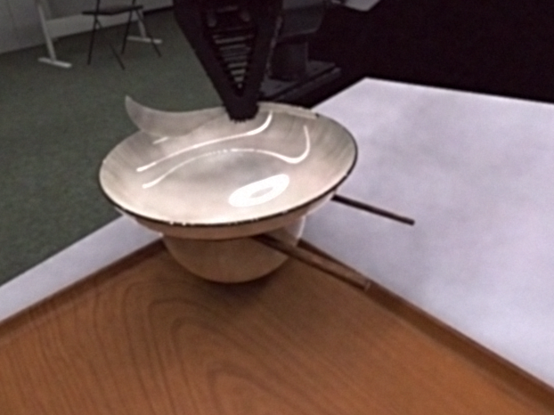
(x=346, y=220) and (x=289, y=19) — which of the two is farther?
(x=289, y=19)

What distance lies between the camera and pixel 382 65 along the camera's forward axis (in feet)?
4.962

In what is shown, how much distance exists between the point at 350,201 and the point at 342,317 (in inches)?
3.19

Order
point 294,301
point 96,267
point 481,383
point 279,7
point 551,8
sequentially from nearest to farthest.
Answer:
point 279,7 → point 481,383 → point 294,301 → point 96,267 → point 551,8

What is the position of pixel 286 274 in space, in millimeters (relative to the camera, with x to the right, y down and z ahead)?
(6, 51, 333)

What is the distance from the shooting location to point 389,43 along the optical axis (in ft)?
4.766

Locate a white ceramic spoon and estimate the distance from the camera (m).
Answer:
(174, 126), 0.270 m

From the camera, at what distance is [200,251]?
0.885ft

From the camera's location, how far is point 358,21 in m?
1.502

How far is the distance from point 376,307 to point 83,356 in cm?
20.1

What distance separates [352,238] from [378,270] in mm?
42

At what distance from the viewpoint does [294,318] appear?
298 mm

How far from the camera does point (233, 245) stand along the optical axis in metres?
0.265

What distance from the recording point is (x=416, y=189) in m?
0.434

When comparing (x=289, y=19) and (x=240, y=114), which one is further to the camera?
(x=289, y=19)

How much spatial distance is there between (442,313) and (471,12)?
4.144ft

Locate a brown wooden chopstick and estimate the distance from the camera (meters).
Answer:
(346, 275), 0.220 meters

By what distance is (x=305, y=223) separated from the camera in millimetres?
389

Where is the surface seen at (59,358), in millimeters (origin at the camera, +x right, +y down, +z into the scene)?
(-145, 100, 269)
